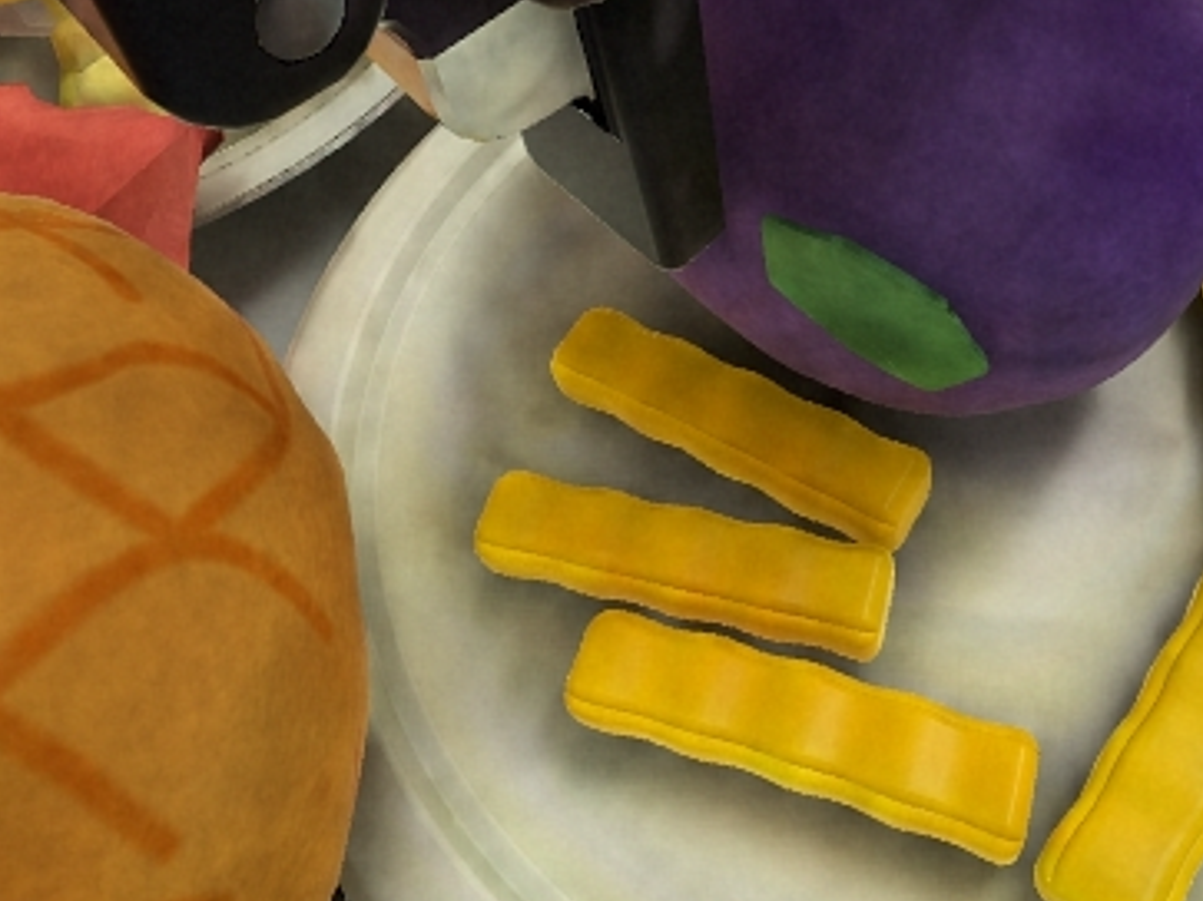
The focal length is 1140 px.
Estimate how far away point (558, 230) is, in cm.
18.4
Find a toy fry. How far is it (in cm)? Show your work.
Pixel: (637, 690)
Opposite edges: (578, 652), (1030, 803)
Apparent span = √((1030 - 578)² + (803 - 652)²) = 477 px
Physical span ≈ 5.0 cm
Distance = focal length × physical span / apparent span = 1140 × 5.0 / 477 = 11.9 cm
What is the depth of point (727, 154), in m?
0.123
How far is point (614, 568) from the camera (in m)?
0.140
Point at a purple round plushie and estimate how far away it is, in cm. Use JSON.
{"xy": [972, 120], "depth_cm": 11.1}
